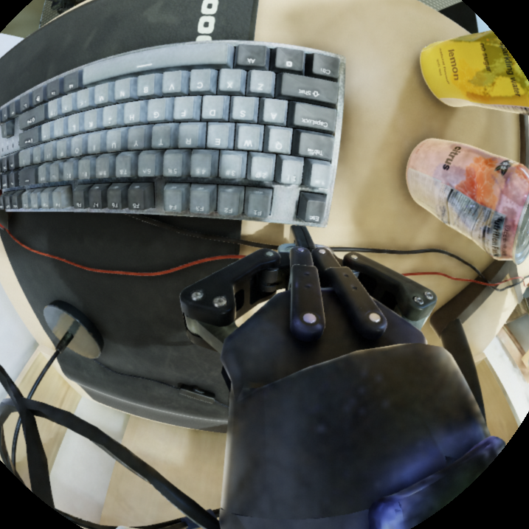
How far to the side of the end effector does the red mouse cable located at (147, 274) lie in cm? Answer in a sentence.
It's 14.0 centimeters to the left.
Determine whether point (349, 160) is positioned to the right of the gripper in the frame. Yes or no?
Yes
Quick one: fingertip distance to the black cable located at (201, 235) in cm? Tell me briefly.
Estimated at 8.1 centimeters.
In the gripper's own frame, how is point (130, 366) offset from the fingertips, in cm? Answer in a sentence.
In the gripper's frame, the offset from the fingertips to point (130, 366) is 24.3 centimeters to the left, 26.3 centimeters down and 2.2 centimeters forward.
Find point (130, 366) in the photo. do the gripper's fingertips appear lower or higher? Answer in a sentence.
In the photo, the gripper's fingertips appear higher than point (130, 366).
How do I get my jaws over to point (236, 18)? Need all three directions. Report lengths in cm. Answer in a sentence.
Move the gripper 4.7 centimeters to the left, 17.5 centimeters up and 2.1 centimeters forward.
